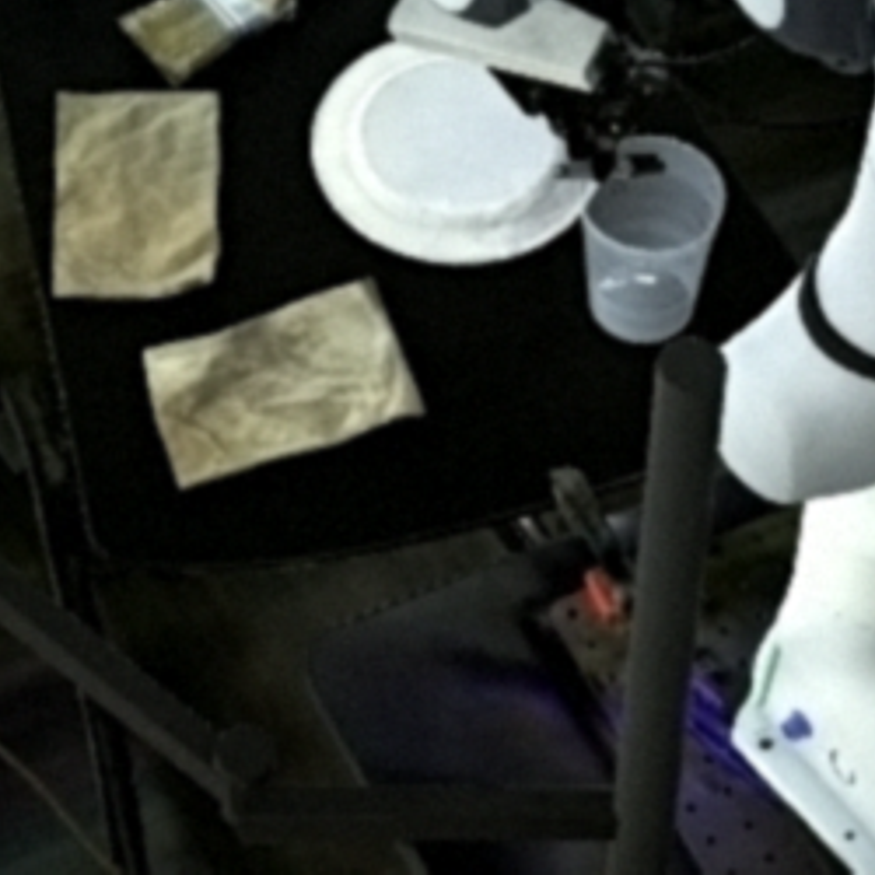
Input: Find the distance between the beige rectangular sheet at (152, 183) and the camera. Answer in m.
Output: about 3.97 m
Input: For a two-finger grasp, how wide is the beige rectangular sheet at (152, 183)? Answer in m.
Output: about 0.10 m
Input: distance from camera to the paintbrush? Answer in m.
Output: about 4.03 m
